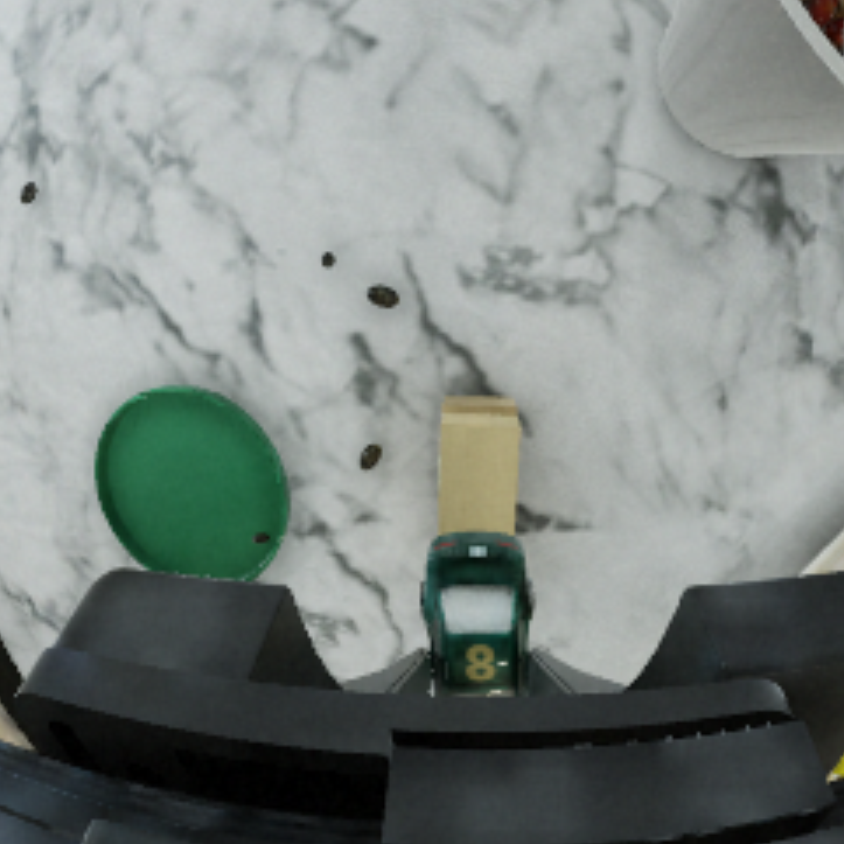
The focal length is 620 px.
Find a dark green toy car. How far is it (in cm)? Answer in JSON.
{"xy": [478, 607], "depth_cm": 13.9}
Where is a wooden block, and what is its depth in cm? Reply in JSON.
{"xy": [471, 464], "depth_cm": 19.4}
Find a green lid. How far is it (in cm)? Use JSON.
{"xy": [152, 481], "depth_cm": 22.5}
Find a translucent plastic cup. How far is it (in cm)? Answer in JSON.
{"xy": [768, 47], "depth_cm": 10.4}
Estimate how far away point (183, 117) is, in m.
0.20
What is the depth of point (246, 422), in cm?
21.4
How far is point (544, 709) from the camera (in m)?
0.04
